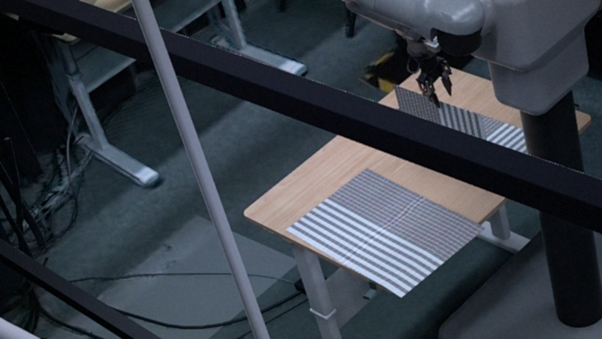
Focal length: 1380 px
Determine whether the spot at <88, 27> is positioned at a distance of less than 10 feet from the camera. Answer: yes
How far off is the striped placemat at <413, 224> from whoever took this picture, in feet? Answer in a sentence. Answer: The distance from the camera to the striped placemat at <413, 224> is 11.7 feet.
What's the 3D distance the spot at <485, 234> to the striped placemat at <413, 224>, in feet? Answer in a sentence. Answer: The vector from the spot at <485, 234> to the striped placemat at <413, 224> has a length of 2.8 feet.
For the log: distance between the spot at <303, 147> and the spot at <394, 335>, in feet? Answer in a sentence. Answer: Going straight from the spot at <303, 147> to the spot at <394, 335> covers 3.5 feet.
Please compute the straight-line distance between the spot at <88, 27> and the spot at <55, 256>. I need it in feet. Answer in a sentence. Answer: A string stretched from the spot at <88, 27> to the spot at <55, 256> would measure 9.6 feet.
